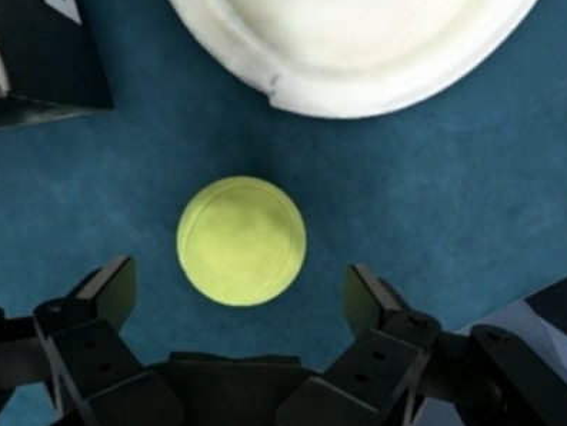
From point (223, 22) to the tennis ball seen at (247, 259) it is 4.6 inches.
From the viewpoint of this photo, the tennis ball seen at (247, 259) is 6.1 inches away.
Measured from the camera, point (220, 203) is 6.3 inches away.
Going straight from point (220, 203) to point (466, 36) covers 5.9 inches.
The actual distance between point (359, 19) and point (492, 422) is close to 7.2 inches.
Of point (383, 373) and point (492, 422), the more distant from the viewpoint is point (492, 422).
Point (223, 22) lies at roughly 6.8 inches from the camera.
